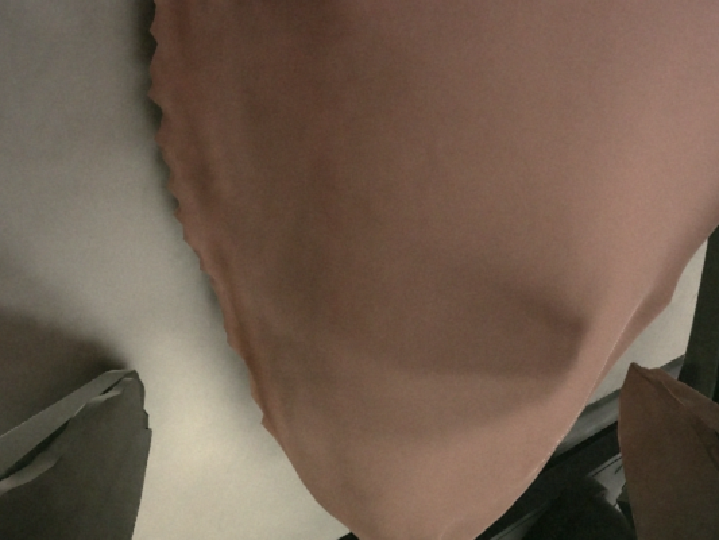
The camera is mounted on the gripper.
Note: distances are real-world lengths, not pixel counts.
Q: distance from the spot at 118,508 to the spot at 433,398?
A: About 4.6 centimetres
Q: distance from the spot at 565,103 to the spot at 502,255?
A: About 2.4 centimetres
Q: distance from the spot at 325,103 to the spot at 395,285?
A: About 2.9 centimetres
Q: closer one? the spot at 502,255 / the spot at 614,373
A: The spot at 502,255
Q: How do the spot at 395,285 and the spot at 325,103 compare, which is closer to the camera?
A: The spot at 325,103
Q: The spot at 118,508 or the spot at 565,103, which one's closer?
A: The spot at 565,103
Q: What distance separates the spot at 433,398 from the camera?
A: About 13.7 centimetres
